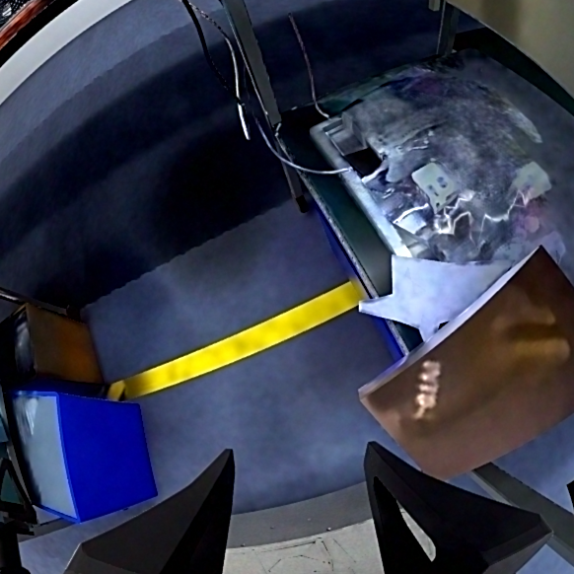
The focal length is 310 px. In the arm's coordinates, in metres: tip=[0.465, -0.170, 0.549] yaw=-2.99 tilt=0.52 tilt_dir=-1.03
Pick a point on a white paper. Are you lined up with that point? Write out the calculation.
White paper: pixel (420, 282)
Where the gripper would land: (340, 373)
Gap right in the image ≈ 0.113 m
Gap up in the image ≈ 0.123 m
Image right, in the arm's axes = (cos(yaw), sin(yaw)) = (cos(-2.99), sin(-2.99)) = (-0.989, -0.151)
Image up, in the arm's axes = (-sin(yaw), cos(yaw)) = (0.151, -0.989)
Move = gap right × image right + gap up × image up = 0.113 × (-0.989, -0.151) + 0.123 × (0.151, -0.989) = (-0.093, -0.139) m
Target = tip + move = (0.465, -0.170) + (-0.093, -0.139) = (0.372, -0.309) m
Length of the move = √((-0.093)² + (-0.139)²) = 0.167 m
Lined up (within 0.02 m)? 0.167 ≥ 0.02, so no
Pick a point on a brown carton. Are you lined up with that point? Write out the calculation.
Brown carton: pixel (527, 379)
Where the gripper would land: (340, 373)
Gap right in the image ≈ 0.169 m
Gap up in the image ≈ 0.005 m
Image right, in the arm's axes = (cos(yaw), sin(yaw)) = (cos(-2.99), sin(-2.99)) = (-0.989, -0.151)
Image up, in the arm's axes = (-sin(yaw), cos(yaw)) = (0.151, -0.989)
Move = gap right × image right + gap up × image up = 0.169 × (-0.989, -0.151) + 0.005 × (0.151, -0.989) = (-0.166, -0.030) m
Target = tip + move = (0.465, -0.170) + (-0.166, -0.030) = (0.299, -0.200) m
Length of the move = √((-0.166)² + (-0.030)²) = 0.169 m
Lined up (within 0.02 m)? 0.169 ≥ 0.02, so no
